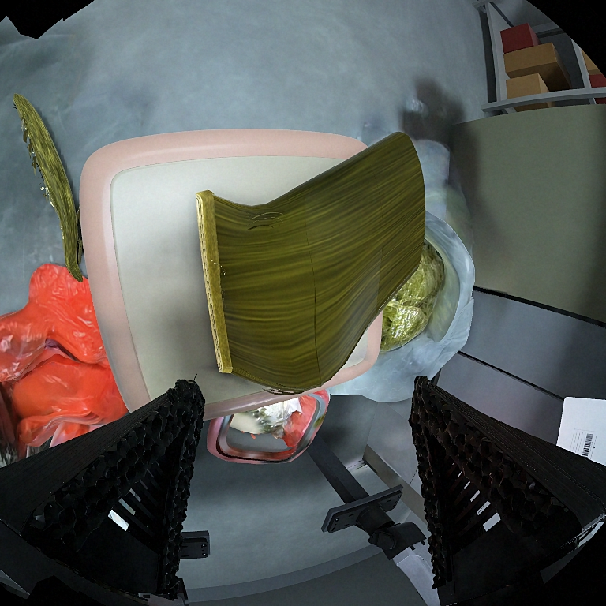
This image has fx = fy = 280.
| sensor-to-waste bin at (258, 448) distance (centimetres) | 57.0 |
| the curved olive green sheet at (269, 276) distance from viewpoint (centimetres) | 17.0 |
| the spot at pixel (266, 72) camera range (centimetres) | 58.4 |
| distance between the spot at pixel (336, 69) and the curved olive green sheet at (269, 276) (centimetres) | 85.1 |
